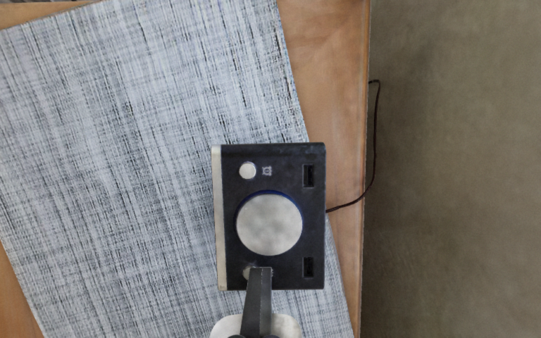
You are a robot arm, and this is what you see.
Operator: What depth would a depth sensor at the camera report for the power cord at (x=375, y=115), in millimeters?
Robot: 195 mm.
Operator: For the log: distance between the spot at pixel (x=7, y=15) and the power cord at (x=375, y=115), in millimeters?
Robot: 376 mm.
Operator: How far into the scene is the spot at pixel (x=94, y=4), counting from the camera, in millimeters?
Robot: 149 mm.
Operator: Report the depth value at the spot at pixel (x=377, y=3). I need it in millimeters.
Robot: 268 mm.
Operator: Compute the depth of the spot at pixel (x=403, y=67) in camera coordinates. I need it in millimeters.
Robot: 217 mm.
Operator: Which one is closer to the lens, the spot at pixel (x=518, y=136) or the spot at pixel (x=7, y=15), in this image?
Robot: The spot at pixel (x=518, y=136).
Operator: how far between the spot at pixel (x=403, y=67) and the spot at pixel (x=377, y=3)
I need it in millimeters.
Robot: 144 mm.
